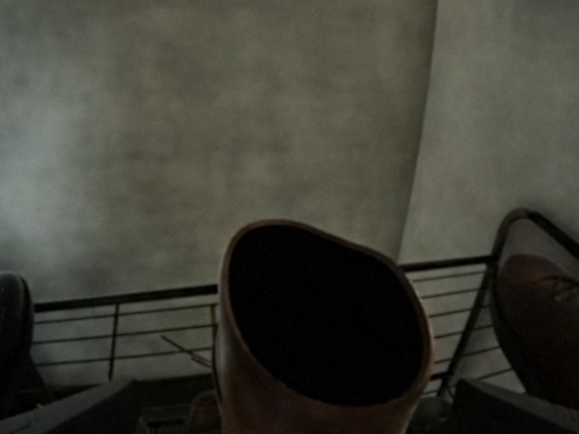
**What's the distance to the brown boot near (x=318, y=383) from the camera position?**
about 276 mm

**Looking at this photo, what's the depth of the surface at (x=389, y=145)?**
about 681 mm

**Is the surface at (x=344, y=364) nearer than 510 mm to the camera or not?**
yes

**Which sits in front relative to the camera, the surface at (x=61, y=356) or the surface at (x=205, y=399)?**
the surface at (x=205, y=399)

**The surface at (x=365, y=341) — depth?**
about 168 mm

**Depth estimate for the surface at (x=115, y=391), please.**
about 85 mm

**In this picture, how far from the camera is the surface at (x=529, y=5)?**
about 404 mm

**What is the direct line distance between the brown boot near (x=318, y=383) and the surface at (x=529, y=5)?**
about 472 mm

